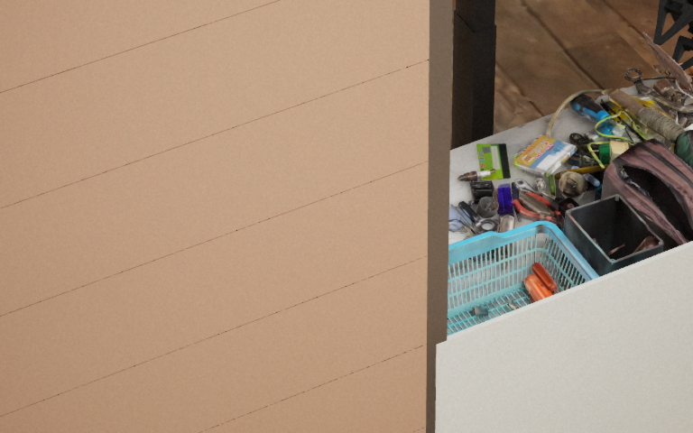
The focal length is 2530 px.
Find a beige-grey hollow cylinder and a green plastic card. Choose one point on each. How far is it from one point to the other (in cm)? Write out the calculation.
Beige-grey hollow cylinder: pixel (571, 181), depth ≈ 421.7 cm
Green plastic card: pixel (498, 157), depth ≈ 430.0 cm
Gap across the image ≈ 12.4 cm
Depth gap = 430.0 - 421.7 = 8.3 cm
Straight-line distance = sqrt(gap across the image^2 + depth gap^2) = sqrt(12.4^2 + 8.3^2) = 14.9 cm
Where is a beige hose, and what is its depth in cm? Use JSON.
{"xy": [572, 96], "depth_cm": 435.2}
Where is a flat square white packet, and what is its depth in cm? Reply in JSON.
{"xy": [531, 161], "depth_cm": 426.1}
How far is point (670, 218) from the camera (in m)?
4.179
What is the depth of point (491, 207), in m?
4.176
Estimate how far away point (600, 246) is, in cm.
408.3
